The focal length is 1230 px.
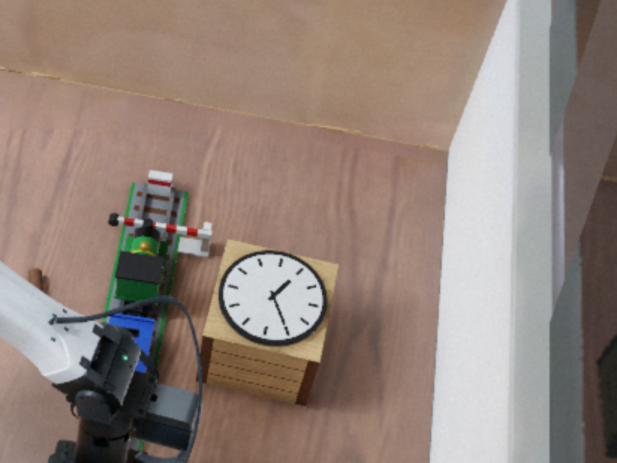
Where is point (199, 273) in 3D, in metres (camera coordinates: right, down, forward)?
(-0.147, 0.057, 1.652)

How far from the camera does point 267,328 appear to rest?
1472mm

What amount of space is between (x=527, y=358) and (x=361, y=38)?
624mm

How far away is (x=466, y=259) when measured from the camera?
1.545 metres

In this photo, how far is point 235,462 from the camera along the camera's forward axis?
1.506 metres

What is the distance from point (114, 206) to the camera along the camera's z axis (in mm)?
1693

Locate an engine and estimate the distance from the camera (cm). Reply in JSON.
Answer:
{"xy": [138, 274], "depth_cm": 153.0}

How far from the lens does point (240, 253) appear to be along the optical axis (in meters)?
1.535

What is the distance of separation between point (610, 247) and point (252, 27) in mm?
751

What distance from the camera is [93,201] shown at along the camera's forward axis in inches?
66.63

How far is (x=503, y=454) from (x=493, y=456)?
0.042 metres

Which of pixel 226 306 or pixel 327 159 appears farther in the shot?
pixel 327 159

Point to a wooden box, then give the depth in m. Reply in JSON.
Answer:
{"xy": [267, 369], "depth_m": 1.501}

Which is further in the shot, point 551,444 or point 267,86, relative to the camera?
point 267,86

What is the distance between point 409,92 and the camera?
1.745 meters

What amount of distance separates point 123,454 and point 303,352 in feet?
0.854

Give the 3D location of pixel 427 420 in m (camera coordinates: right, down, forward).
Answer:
(0.154, 0.243, 1.578)

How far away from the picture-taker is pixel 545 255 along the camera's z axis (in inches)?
50.14
